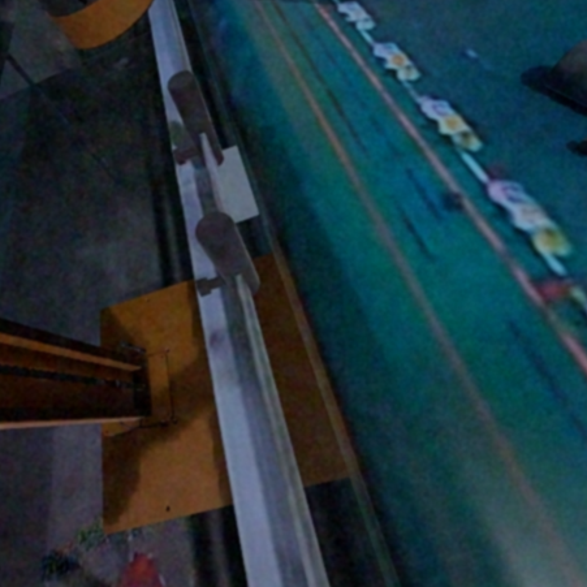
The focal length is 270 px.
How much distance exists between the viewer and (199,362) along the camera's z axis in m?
0.692

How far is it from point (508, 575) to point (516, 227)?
152mm

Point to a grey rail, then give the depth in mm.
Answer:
(264, 501), 137 mm

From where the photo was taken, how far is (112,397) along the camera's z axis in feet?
1.749

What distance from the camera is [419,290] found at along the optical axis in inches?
6.19

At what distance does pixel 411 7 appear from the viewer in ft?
0.834

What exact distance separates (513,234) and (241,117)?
22.6cm

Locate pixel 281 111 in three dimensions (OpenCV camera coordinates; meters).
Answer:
(-0.017, -0.142, 0.221)

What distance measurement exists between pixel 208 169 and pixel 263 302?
578 mm

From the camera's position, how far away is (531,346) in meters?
0.145

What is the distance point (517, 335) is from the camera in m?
0.147

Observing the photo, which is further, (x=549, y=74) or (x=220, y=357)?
(x=549, y=74)

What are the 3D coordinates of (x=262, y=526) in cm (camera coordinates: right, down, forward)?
(-2.0, 11.6, 13.3)

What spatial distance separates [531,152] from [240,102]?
0.220 metres

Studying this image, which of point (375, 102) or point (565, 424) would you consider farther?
point (375, 102)

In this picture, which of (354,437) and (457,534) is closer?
(457,534)

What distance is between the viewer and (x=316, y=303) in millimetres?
175

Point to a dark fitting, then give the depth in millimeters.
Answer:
(223, 246), 124 millimeters

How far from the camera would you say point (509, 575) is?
114 mm
